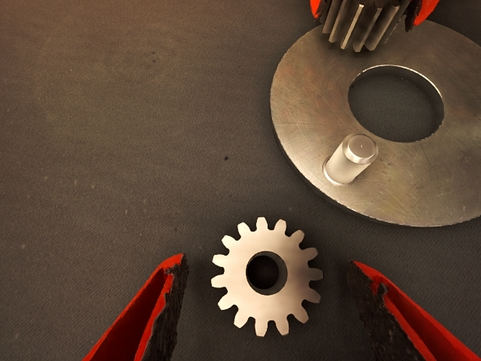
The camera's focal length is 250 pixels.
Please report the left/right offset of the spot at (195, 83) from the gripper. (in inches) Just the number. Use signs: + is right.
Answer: -1.7
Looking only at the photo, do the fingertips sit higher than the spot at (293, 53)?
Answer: no
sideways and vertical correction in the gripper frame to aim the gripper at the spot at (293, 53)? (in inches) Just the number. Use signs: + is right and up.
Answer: (0.7, 3.6)
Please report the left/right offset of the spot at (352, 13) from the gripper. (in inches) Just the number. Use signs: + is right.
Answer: 1.7
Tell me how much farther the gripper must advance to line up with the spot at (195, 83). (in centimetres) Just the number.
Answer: 8.1
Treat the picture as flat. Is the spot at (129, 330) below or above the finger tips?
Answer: below
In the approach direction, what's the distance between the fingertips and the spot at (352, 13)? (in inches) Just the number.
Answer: 2.7
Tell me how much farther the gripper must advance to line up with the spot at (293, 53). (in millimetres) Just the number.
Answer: 84
